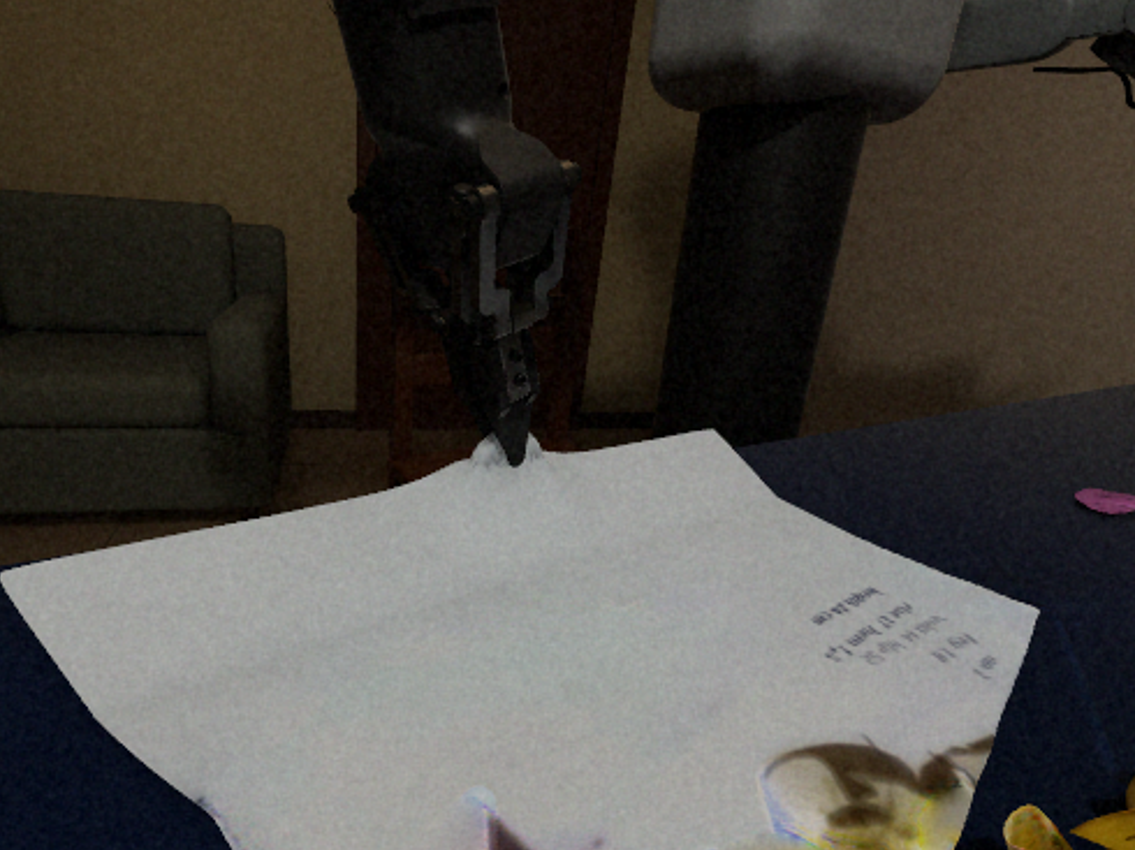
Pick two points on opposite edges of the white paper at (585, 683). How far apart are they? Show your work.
Physical size ≈ 29.4 cm
Opposite edges: (71, 683), (1014, 683)
Size in pixels = 1014 - 71 = 943 px
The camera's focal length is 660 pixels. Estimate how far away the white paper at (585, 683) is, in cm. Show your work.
Distance = focal length × physical size / size in pixels = 660 × 29.4 / 943 = 20.6 cm
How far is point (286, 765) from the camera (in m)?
0.167
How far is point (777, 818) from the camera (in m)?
0.164
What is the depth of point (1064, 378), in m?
1.353
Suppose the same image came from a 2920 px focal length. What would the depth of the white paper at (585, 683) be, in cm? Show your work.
Distance = focal length × physical size / size in pixels = 2920 × 29.4 / 943 = 91.0 cm
